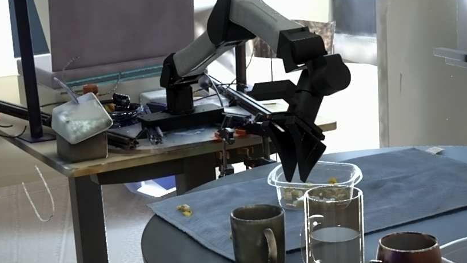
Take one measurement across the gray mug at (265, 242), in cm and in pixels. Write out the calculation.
Physical size ≈ 8.5 cm
Opposite edges: (232, 243), (285, 242)
Size in pixels = √((285 − 232)² + (243 − 242)²) = 53 px
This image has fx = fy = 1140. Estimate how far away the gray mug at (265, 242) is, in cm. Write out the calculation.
Depth = focal length × physical size / size in pixels = 1140 × 8.5 / 53 = 182.8 cm
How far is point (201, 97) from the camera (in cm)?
299.2
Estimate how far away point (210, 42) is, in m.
2.415
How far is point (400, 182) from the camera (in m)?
2.285
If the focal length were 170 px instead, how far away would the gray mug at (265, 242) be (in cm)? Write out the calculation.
Depth = focal length × physical size / size in pixels = 170 × 8.5 / 53 = 27.3 cm
